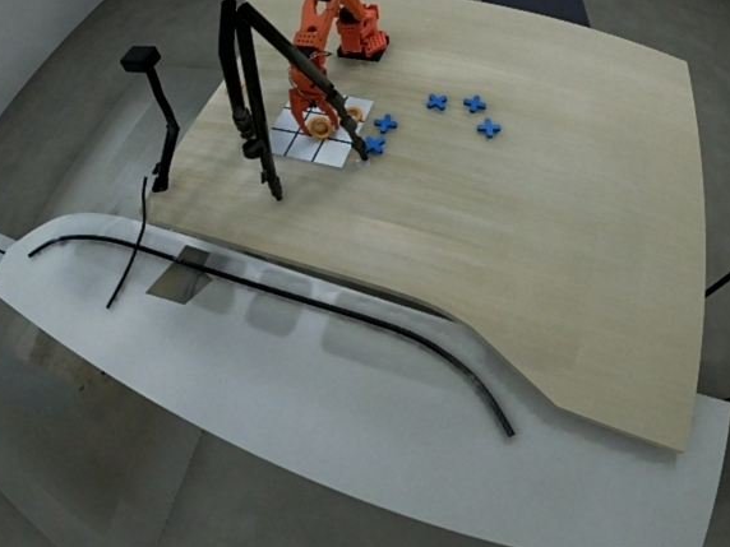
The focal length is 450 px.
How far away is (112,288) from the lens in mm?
792

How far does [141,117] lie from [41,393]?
1.431 meters

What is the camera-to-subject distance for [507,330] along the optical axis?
64.8 centimetres

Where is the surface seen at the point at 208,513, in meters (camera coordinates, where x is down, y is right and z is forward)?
(0.782, -0.509, 1.245)

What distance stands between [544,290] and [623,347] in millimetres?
161

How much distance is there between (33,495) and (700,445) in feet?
6.946

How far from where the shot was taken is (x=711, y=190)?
58.96 inches

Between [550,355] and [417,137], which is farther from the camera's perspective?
[417,137]

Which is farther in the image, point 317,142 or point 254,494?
point 254,494

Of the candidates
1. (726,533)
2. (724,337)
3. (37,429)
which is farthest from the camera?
(37,429)

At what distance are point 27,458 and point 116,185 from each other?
1295mm

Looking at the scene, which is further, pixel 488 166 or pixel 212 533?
pixel 212 533

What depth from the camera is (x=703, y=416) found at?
569 millimetres

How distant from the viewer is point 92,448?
1361mm

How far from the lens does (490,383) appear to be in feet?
2.126

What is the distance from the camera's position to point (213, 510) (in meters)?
1.248

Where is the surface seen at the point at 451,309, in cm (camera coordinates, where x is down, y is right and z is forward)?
(5.5, 13.2, 67.2)

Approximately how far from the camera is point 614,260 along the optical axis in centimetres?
67.0

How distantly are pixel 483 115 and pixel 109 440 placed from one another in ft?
5.218

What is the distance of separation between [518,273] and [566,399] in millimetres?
213

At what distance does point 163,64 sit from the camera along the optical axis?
2.195 meters

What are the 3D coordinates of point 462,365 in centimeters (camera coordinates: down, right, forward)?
(13.9, 14.7, 65.4)

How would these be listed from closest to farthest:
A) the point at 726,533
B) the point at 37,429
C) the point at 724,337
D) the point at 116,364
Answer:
the point at 116,364 → the point at 726,533 → the point at 724,337 → the point at 37,429
